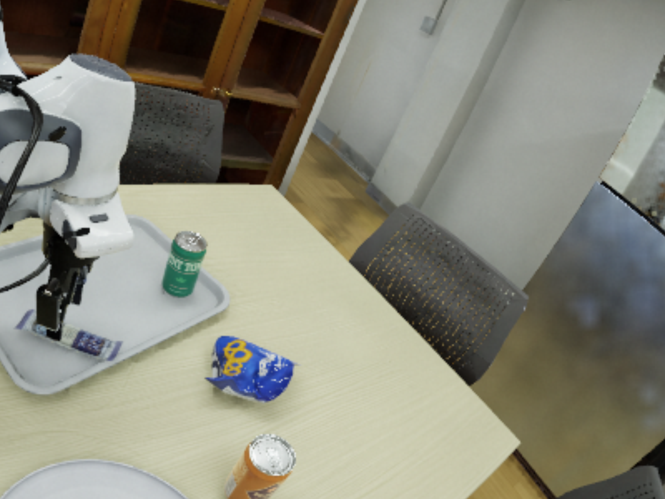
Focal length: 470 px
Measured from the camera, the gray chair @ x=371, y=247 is 1.2 metres away.
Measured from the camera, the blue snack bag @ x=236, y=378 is 0.6 metres away.
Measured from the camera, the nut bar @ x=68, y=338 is 0.6 metres away.
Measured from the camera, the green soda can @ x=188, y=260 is 0.7 metres away.
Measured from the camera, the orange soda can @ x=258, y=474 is 0.4 metres away.
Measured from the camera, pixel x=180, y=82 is 1.5 metres away.
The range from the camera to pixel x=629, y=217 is 1.4 metres.
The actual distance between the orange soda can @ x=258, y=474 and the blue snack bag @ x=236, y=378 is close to 0.2 metres.
